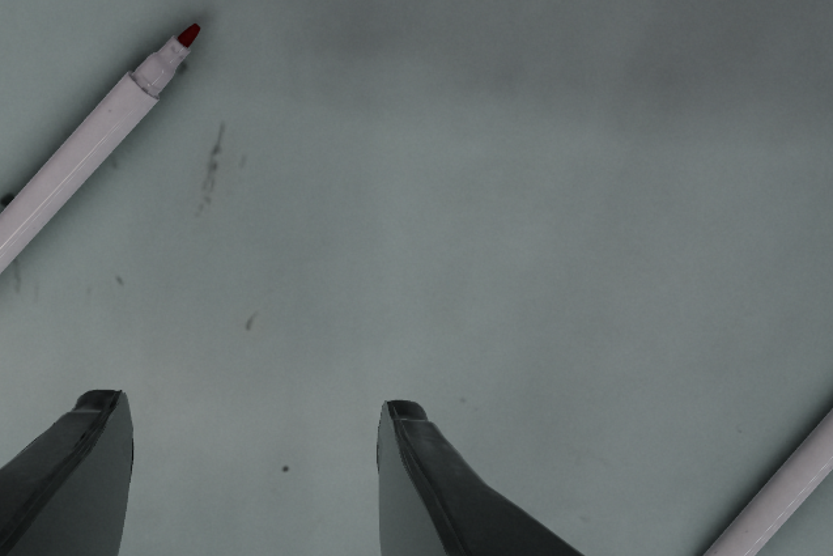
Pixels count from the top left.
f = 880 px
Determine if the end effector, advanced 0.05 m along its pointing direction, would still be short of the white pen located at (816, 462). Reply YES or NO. NO
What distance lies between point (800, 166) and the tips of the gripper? 0.15 m
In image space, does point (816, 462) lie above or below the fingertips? below
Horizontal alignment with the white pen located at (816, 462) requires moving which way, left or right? right
